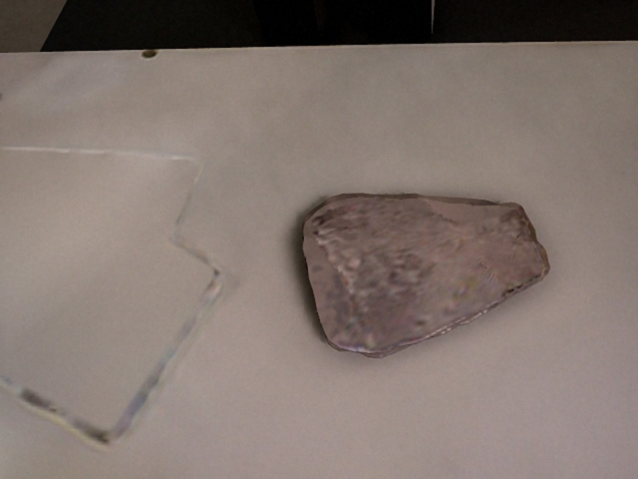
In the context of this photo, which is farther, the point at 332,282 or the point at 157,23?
the point at 157,23

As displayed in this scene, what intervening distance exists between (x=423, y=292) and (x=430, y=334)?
0.036 feet

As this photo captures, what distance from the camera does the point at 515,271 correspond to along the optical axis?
0.144 meters

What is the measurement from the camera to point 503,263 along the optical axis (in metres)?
0.145

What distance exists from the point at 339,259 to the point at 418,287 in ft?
0.073

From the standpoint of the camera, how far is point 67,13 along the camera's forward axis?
1.876 ft

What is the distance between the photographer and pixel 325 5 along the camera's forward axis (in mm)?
499

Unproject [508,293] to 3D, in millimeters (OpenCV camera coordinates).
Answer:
(48, 14, 142)

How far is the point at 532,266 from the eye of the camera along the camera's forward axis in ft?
0.474

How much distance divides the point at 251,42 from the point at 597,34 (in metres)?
0.282

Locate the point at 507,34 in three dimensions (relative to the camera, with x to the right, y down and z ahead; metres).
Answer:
(0.151, -0.164, 0.452)

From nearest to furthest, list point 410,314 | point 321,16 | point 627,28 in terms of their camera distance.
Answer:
point 410,314, point 627,28, point 321,16

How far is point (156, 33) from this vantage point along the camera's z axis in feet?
1.742

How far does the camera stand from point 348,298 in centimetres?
14.8

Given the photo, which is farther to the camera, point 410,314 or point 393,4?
point 393,4

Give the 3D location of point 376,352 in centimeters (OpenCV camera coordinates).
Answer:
(1.4, 2.9, 14.3)

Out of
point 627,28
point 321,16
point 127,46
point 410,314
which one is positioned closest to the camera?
point 410,314

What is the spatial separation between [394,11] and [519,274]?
1.189 feet

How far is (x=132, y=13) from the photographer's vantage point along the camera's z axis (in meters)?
0.553

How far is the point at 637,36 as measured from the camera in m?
0.428
